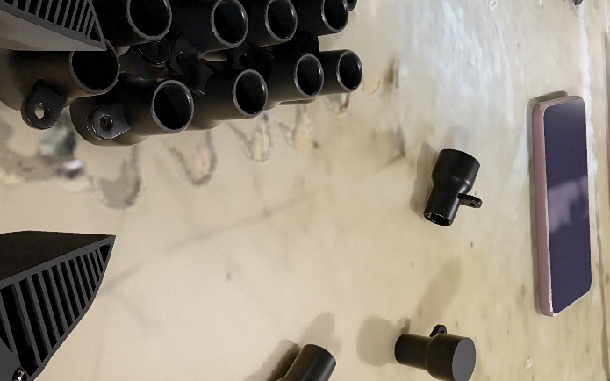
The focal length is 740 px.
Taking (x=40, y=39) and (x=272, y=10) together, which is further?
(x=272, y=10)

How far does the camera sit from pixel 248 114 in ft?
0.904

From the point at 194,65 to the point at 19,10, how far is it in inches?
5.21

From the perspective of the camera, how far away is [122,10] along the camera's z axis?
9.30 inches

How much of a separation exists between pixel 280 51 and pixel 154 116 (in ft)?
0.345

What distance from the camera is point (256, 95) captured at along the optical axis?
0.931 ft

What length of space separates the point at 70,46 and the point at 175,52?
0.097 meters

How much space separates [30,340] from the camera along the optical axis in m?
0.147

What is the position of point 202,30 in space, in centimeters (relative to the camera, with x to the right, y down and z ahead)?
(-3.6, -5.6, 26.5)

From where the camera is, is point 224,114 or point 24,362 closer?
point 24,362

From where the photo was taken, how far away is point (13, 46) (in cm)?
17.8

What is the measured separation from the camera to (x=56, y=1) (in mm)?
157

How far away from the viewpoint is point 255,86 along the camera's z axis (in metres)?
0.283

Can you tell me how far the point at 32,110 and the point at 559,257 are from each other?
447 mm

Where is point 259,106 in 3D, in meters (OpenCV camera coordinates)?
(-0.017, -0.031, 0.281)

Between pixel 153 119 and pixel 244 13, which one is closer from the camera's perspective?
pixel 153 119

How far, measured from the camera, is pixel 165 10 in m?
0.248
